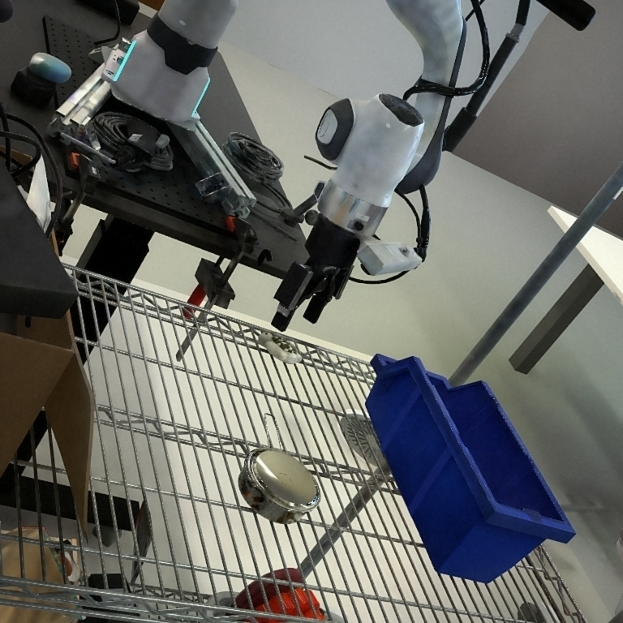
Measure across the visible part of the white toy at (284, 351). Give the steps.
Actual size ≈ 7.1 cm
Opposite edges: (258, 336), (300, 360)
Size in pixels = √((300 - 258)² + (360 - 336)²) = 48 px
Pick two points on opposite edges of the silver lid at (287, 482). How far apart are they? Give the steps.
Actual size ≈ 9.8 cm
Opposite edges: (250, 453), (317, 506)
Size in pixels = √((317 - 250)² + (506 - 453)²) = 85 px
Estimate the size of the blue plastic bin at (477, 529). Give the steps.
Actual size ≈ 30.7 cm
Opposite edges: (405, 358), (513, 566)
Size in pixels = √((513 - 405)² + (566 - 358)²) = 234 px
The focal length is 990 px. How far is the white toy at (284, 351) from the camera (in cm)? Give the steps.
Distance from the camera = focal length × actual size / size in pixels = 990 × 7.1 / 48 = 146.4 cm
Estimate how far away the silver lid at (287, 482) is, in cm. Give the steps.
Distance from the camera = focal length × actual size / size in pixels = 990 × 9.8 / 85 = 114.1 cm
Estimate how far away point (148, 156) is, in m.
1.52
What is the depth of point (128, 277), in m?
1.62
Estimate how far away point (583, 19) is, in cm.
139.3
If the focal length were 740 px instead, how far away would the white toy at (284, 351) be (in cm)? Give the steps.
Distance from the camera = focal length × actual size / size in pixels = 740 × 7.1 / 48 = 109.5 cm
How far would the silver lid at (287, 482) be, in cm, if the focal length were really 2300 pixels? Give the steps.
Distance from the camera = focal length × actual size / size in pixels = 2300 × 9.8 / 85 = 265.2 cm
